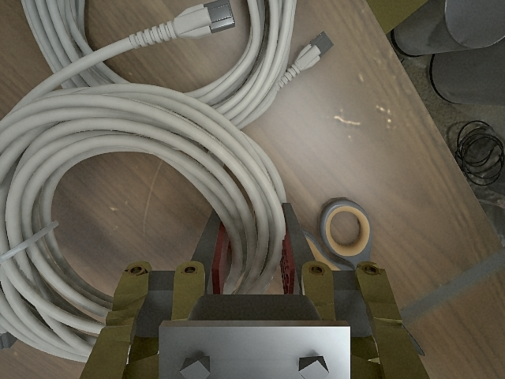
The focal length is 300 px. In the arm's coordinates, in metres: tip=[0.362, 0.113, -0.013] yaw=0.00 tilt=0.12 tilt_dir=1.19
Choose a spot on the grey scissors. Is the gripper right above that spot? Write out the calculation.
Grey scissors: pixel (348, 253)
Going straight down, the gripper lands at: (249, 186)
Error right in the picture: about 0.082 m
Error up in the picture: about -0.055 m
Picture right, in the arm's axes = (cos(yaw), sin(yaw)) = (cos(0.00), sin(0.00)) = (1.000, 0.000)
Picture up, in the arm's axes = (-sin(yaw), cos(yaw)) = (0.000, 1.000)
Move = error right * picture right + error up * picture up = 0.082 * (1.000, 0.000) + (-0.055) * (0.000, 1.000) = (0.082, -0.055) m
Target = tip + move = (0.362, 0.113) + (0.082, -0.055) = (0.444, 0.058) m
Length of the move = sqrt(0.082^2 + (-0.055)^2) = 0.099 m
Lined up (within 0.02 m)? 0.099 >= 0.02, so no
